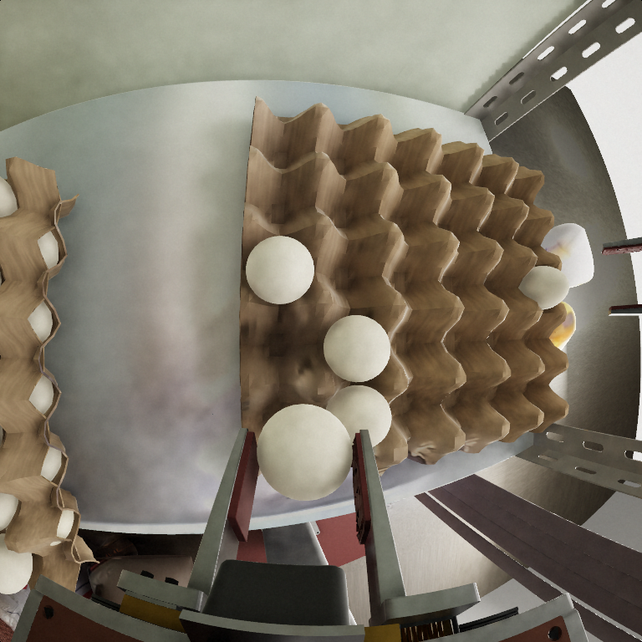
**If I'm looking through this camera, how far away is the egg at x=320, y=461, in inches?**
Approximately 4.3 inches.

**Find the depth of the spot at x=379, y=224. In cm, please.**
Approximately 20.7 centimetres.

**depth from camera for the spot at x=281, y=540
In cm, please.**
Approximately 68.7 centimetres.

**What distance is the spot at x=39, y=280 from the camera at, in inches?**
Approximately 5.6 inches.

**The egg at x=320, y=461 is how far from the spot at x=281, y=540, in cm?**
Approximately 79.4 centimetres.

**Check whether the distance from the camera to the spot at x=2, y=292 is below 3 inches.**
Nope.

